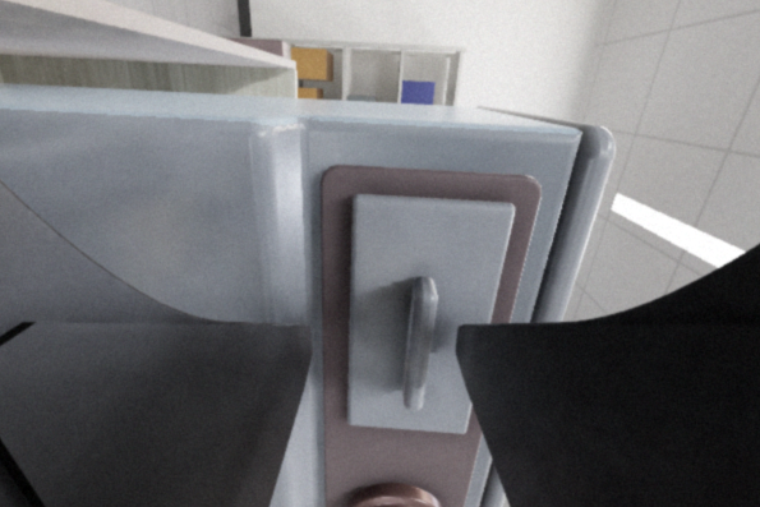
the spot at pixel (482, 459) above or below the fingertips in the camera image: below
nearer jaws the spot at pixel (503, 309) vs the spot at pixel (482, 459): the spot at pixel (503, 309)
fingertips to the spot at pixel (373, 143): 6.4 cm
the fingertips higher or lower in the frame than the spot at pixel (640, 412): higher
